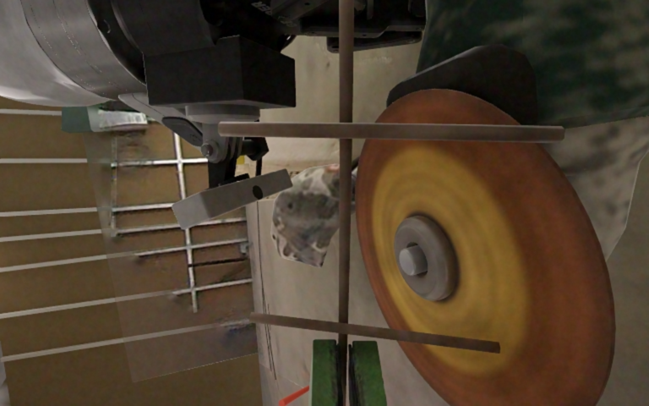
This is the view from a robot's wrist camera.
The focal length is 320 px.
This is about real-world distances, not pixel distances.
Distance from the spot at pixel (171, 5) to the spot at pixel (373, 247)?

Looks like 13.6 centimeters.

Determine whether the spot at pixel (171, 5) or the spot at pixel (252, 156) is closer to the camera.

The spot at pixel (171, 5) sits closer.

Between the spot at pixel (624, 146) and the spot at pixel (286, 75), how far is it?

Roughly 14.5 centimeters in a straight line.

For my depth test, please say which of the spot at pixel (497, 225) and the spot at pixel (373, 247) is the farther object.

The farther one is the spot at pixel (373, 247).

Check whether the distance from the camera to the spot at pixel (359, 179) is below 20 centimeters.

Yes

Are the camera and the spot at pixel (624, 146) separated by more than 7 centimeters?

Yes

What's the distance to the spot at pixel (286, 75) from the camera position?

Around 17.5 centimeters.

